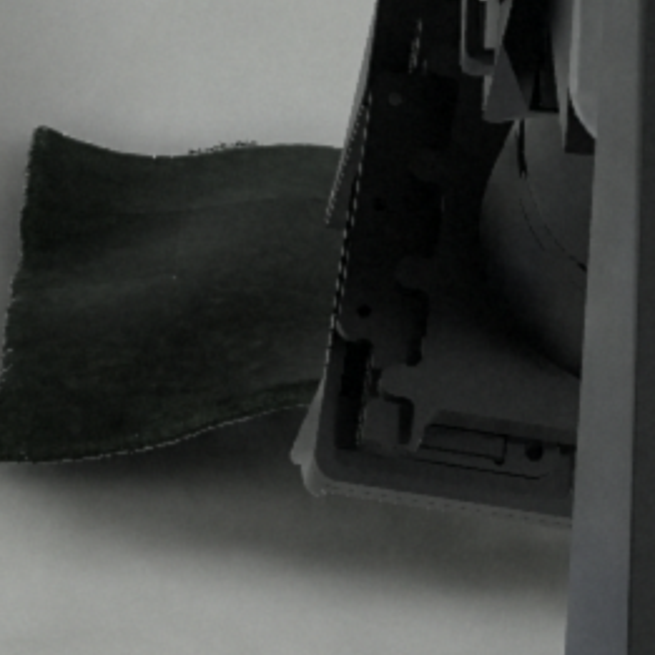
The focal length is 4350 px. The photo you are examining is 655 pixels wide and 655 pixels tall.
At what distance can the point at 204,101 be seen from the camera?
1.030 m

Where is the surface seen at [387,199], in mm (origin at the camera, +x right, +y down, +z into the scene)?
(11, -23, 777)

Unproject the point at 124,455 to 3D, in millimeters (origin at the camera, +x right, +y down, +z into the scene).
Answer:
(-43, 27, 911)

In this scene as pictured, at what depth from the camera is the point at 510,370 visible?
2.511ft

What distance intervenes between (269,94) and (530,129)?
330mm

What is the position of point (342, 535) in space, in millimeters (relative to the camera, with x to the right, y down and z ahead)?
(3, 43, 892)

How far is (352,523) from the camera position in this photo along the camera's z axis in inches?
35.28

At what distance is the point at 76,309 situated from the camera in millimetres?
938

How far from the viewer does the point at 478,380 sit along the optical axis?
0.764m

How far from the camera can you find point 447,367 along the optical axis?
76.4 centimetres

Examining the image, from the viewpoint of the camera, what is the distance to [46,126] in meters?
0.992

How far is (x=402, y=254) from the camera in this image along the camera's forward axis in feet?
2.542

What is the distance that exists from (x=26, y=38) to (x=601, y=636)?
26.71 inches

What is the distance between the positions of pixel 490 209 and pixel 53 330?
0.197 m

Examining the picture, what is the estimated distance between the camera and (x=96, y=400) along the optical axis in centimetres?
90.9
